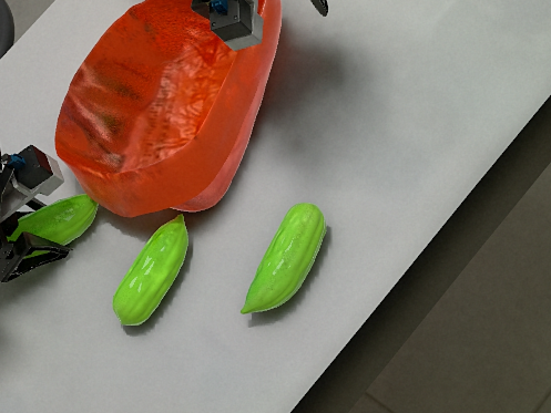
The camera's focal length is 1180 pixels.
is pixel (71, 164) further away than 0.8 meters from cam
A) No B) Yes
B)
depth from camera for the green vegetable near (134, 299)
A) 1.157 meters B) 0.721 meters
A)
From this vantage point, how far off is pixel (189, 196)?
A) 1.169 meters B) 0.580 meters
A)
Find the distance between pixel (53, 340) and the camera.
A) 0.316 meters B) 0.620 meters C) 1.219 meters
C)
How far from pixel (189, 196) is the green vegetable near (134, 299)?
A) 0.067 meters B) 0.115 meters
B)
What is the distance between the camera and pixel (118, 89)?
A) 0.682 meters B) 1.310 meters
B)
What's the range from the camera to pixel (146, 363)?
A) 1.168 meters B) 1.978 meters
A)
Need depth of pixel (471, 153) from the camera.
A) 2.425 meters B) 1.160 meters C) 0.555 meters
B)
